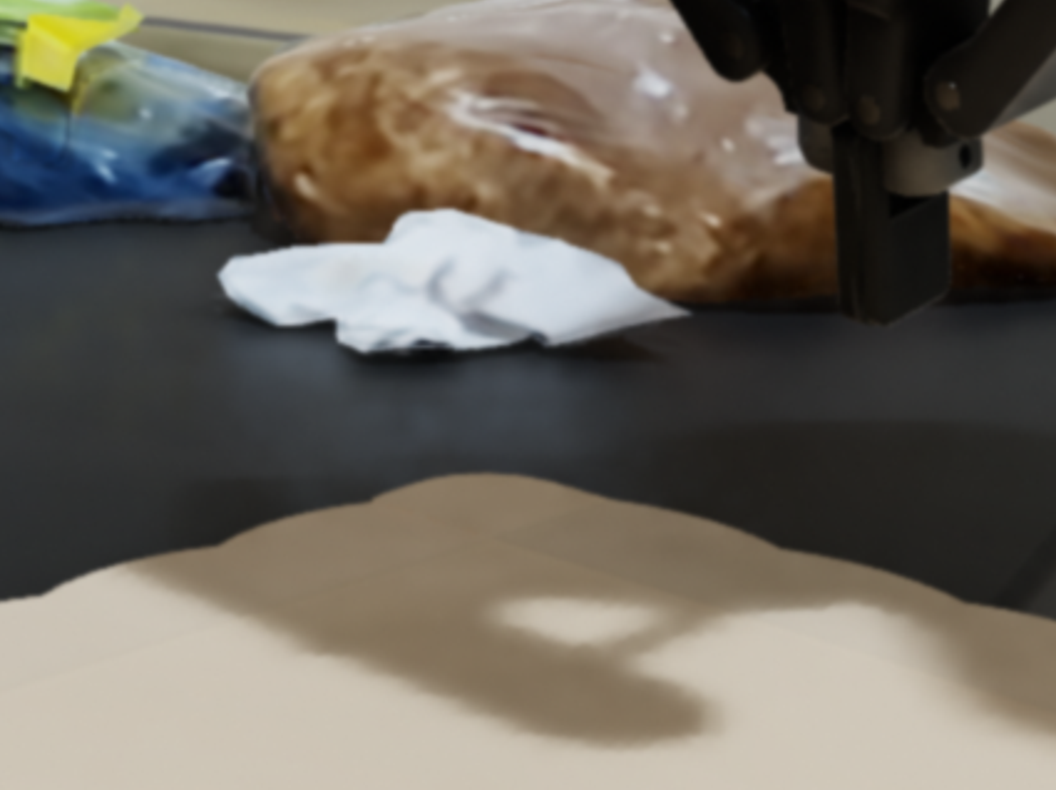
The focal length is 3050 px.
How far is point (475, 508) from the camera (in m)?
0.608
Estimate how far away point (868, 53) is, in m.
0.529
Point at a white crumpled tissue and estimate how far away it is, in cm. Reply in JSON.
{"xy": [436, 294], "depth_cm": 75.1}
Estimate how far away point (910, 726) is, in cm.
51.0
